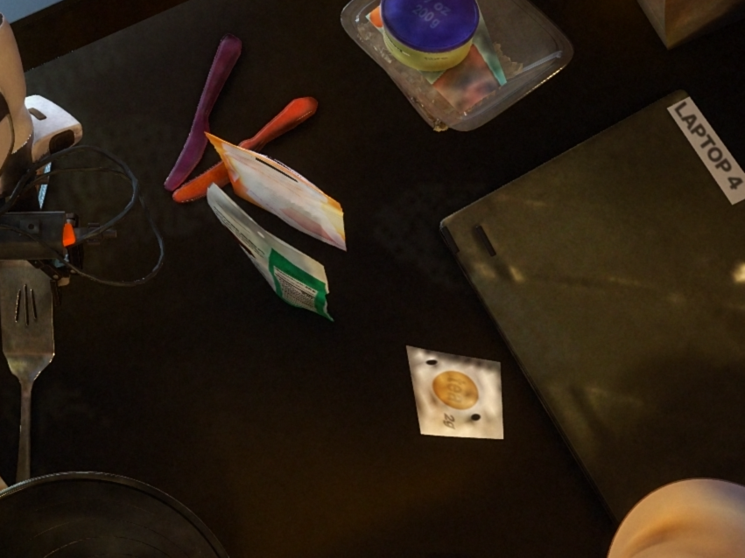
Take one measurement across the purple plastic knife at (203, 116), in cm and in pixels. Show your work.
True size ~ 17.1 cm
Endpoints: (176, 187), (235, 37)
Size in the image = sqrt((235 - 176)**2 + (187 - 37)**2) = 161 px
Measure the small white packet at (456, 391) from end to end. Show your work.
True size ~ 8.6 cm
Endpoints: (414, 390), (501, 394)
Size in the image = sqrt((501 - 414)**2 + (394 - 390)**2) = 87 px
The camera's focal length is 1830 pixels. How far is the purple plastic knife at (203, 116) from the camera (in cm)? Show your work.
Distance = focal length * true size / size in the image = 1830 * 17.1 / 161 = 194.4 cm
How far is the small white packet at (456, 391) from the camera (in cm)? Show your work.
Distance = focal length * true size / size in the image = 1830 * 8.6 / 87 = 180.9 cm
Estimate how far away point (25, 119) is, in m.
1.63
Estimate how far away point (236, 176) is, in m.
1.83
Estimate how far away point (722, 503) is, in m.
1.52
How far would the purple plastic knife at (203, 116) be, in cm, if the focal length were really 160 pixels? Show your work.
Distance = focal length * true size / size in the image = 160 * 17.1 / 161 = 17.0 cm
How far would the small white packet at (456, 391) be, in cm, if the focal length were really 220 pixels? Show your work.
Distance = focal length * true size / size in the image = 220 * 8.6 / 87 = 21.7 cm
